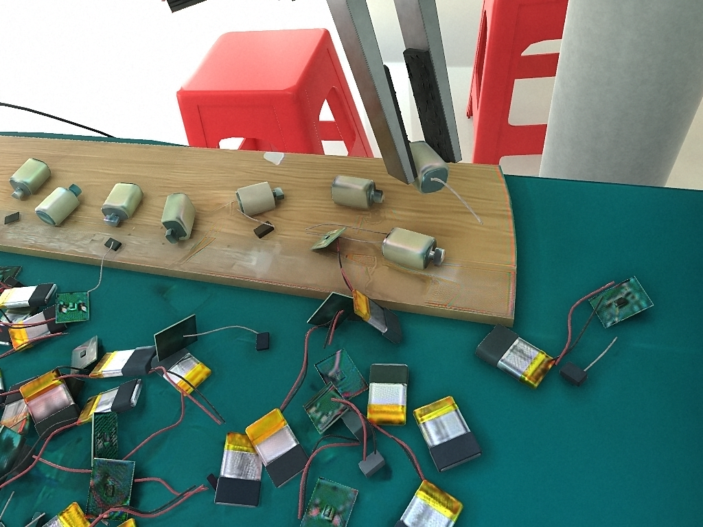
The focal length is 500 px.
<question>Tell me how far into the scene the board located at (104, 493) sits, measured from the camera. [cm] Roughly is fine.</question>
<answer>23</answer>
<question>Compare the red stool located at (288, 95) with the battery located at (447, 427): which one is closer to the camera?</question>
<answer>battery</answer>
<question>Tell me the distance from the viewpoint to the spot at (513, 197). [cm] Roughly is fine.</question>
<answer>32</answer>
